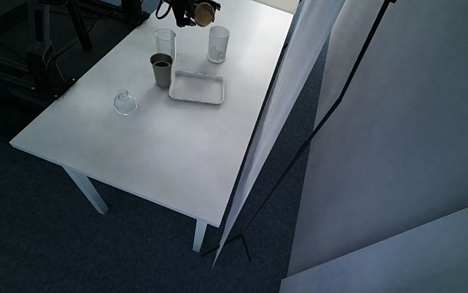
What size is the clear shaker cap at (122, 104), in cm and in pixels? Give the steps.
Physical size ≈ 8.7 cm
Opposite edges: (116, 111), (132, 95)
Size in pixels = √((132 - 116)² + (111 - 95)²) = 23 px
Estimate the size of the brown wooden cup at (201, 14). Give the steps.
Physical size ≈ 7.6 cm
Opposite edges: (194, 14), (214, 15)
Size in pixels = √((214 - 194)² + (15 - 14)²) = 20 px
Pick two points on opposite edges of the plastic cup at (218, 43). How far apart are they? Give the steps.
Physical size ≈ 9.0 cm
Opposite edges: (208, 43), (227, 44)
Size in pixels = √((227 - 208)² + (44 - 43)²) = 19 px
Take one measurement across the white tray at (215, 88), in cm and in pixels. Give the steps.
Physical size ≈ 23.9 cm
Opposite edges: (170, 83), (224, 90)
Size in pixels = √((224 - 170)² + (90 - 83)²) = 54 px
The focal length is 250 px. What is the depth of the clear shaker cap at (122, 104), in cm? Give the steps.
Depth = focal length × physical size / size in pixels = 250 × 8.7 / 23 = 94.6 cm
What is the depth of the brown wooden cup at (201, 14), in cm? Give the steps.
Depth = focal length × physical size / size in pixels = 250 × 7.6 / 20 = 95.0 cm
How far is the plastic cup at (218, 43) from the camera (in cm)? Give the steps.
Depth = focal length × physical size / size in pixels = 250 × 9.0 / 19 = 118.4 cm
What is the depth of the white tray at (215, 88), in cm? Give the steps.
Depth = focal length × physical size / size in pixels = 250 × 23.9 / 54 = 110.6 cm
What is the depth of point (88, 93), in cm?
100.2
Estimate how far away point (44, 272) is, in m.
1.24
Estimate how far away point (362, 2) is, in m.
2.06
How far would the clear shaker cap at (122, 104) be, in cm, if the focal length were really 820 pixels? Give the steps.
Depth = focal length × physical size / size in pixels = 820 × 8.7 / 23 = 310.2 cm
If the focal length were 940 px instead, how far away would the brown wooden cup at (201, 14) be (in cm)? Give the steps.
Depth = focal length × physical size / size in pixels = 940 × 7.6 / 20 = 357.2 cm
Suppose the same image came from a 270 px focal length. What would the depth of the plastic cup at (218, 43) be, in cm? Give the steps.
Depth = focal length × physical size / size in pixels = 270 × 9.0 / 19 = 127.9 cm
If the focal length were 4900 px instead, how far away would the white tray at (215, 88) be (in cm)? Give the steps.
Depth = focal length × physical size / size in pixels = 4900 × 23.9 / 54 = 2168.7 cm
